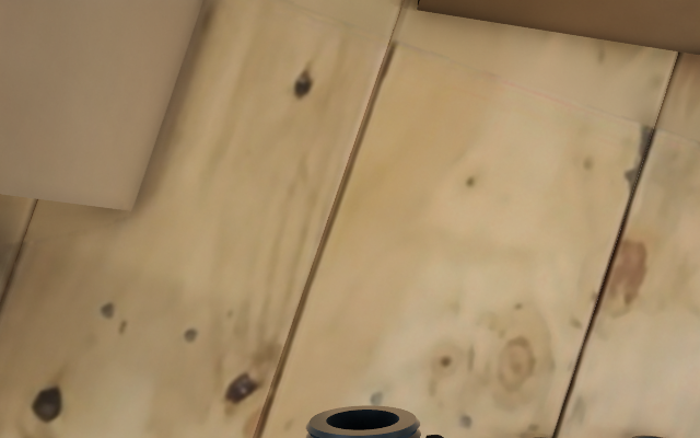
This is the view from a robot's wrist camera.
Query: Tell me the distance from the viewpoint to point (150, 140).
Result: 190 mm
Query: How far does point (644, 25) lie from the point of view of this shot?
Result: 184 mm
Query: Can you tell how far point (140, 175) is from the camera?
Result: 191 mm
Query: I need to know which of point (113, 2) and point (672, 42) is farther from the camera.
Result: point (672, 42)
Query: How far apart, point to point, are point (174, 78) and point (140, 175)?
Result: 36 mm
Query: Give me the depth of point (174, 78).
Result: 193 mm
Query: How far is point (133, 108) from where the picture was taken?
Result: 172 mm
